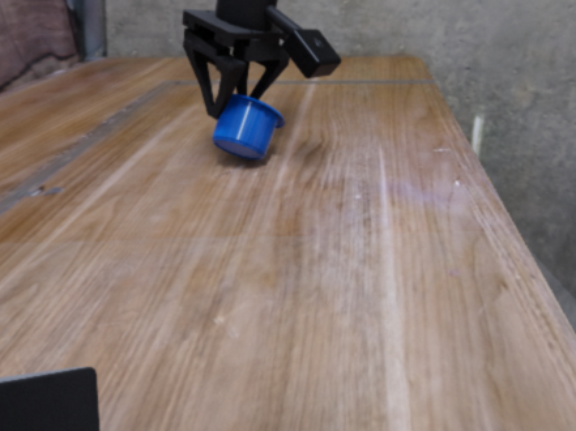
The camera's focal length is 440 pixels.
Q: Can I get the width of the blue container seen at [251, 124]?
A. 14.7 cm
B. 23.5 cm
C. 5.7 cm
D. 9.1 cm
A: C.
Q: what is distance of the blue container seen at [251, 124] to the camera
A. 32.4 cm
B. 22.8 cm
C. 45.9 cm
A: C.
